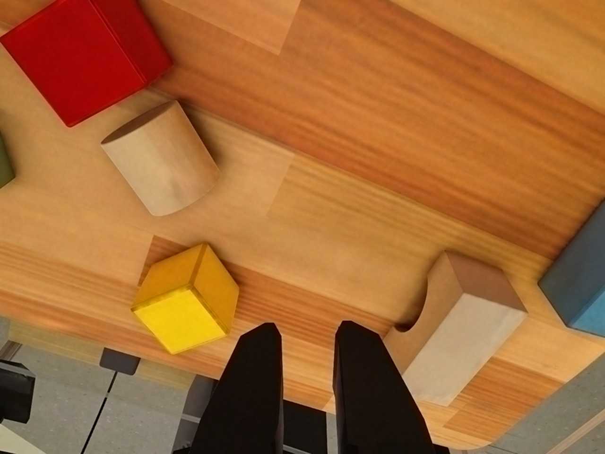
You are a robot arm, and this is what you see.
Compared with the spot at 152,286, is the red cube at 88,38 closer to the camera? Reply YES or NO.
YES

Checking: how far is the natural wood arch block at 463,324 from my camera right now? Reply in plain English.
Roughly 0.173 metres.

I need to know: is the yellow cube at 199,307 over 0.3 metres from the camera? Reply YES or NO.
NO

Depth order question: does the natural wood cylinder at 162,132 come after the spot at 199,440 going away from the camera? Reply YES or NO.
YES

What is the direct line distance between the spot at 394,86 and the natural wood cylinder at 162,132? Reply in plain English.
Just about 0.080 metres.

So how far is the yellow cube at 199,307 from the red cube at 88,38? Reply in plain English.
I get 0.098 metres.

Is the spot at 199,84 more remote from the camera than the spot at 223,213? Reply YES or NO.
NO

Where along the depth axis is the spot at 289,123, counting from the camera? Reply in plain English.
It's roughly 0.161 metres from the lens.

